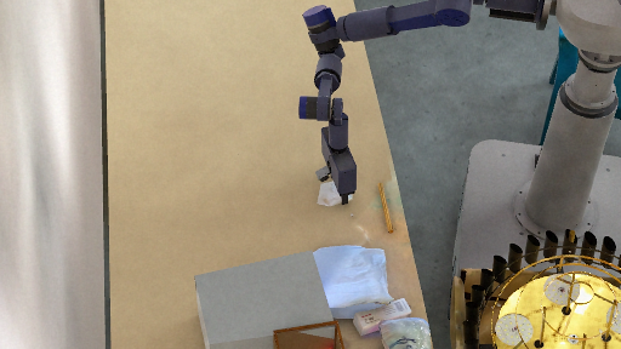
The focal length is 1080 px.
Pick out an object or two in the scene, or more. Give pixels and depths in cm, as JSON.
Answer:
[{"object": "white small product box", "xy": [365, 320], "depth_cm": 240.7}, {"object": "copper-orange tube", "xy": [387, 213], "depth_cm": 263.8}]

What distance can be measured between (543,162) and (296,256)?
1062 millimetres

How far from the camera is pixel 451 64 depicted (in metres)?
4.165

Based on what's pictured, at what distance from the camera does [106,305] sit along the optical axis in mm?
3431

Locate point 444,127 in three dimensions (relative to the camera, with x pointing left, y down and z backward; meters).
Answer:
(-0.491, -0.171, -3.952)

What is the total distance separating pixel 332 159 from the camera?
2549 mm

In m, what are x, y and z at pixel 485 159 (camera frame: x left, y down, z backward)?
(-0.560, -0.048, -3.449)

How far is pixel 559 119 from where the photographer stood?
295.6cm

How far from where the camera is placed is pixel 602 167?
3434mm

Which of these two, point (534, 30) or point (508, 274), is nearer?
point (508, 274)

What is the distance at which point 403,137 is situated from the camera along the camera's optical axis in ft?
12.852

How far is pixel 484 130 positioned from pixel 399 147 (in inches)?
12.90

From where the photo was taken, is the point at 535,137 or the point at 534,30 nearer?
the point at 535,137

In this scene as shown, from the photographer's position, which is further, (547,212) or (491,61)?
(491,61)

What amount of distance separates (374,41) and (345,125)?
181.2 cm

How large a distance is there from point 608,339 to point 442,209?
4.162ft

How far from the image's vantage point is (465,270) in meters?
2.651

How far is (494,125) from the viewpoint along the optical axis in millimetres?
3964
